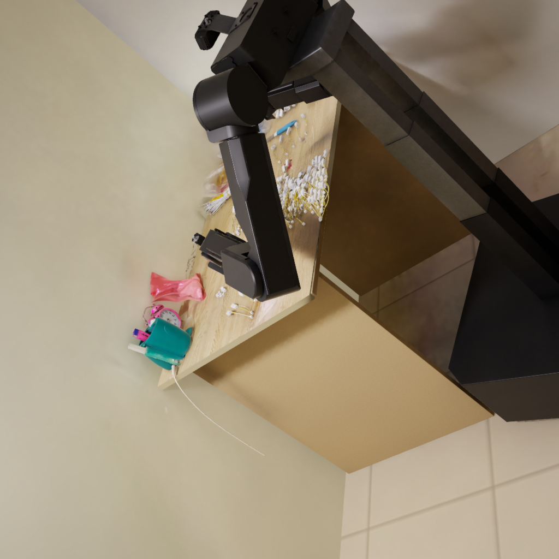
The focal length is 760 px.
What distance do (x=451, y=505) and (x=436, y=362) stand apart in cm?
53.2

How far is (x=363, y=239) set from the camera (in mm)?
2888

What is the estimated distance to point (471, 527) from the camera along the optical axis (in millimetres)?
2058

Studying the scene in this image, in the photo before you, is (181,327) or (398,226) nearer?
(181,327)

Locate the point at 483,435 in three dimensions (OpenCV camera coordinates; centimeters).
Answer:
(59.1, 45.1, 221.0)

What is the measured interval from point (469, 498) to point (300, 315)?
70.4 cm

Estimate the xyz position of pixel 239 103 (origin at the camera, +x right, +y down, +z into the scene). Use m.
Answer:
(-0.079, -0.347, 1.509)

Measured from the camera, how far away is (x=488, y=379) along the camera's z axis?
1.974 m

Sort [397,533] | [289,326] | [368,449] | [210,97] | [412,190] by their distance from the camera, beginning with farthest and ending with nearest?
1. [412,190]
2. [368,449]
3. [397,533]
4. [289,326]
5. [210,97]

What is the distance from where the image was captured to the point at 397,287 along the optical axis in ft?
9.708

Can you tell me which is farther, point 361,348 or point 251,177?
point 361,348

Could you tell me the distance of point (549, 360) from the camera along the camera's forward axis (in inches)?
73.25

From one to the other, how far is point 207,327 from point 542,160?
141.1cm

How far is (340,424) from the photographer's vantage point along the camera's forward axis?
2346 millimetres

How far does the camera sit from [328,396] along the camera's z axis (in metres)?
2.249

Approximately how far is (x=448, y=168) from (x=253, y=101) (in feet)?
1.589

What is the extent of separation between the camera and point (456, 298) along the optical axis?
2655 mm

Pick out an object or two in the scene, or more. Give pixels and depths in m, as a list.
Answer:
- teal pen holder [164,333]: 2.107 m
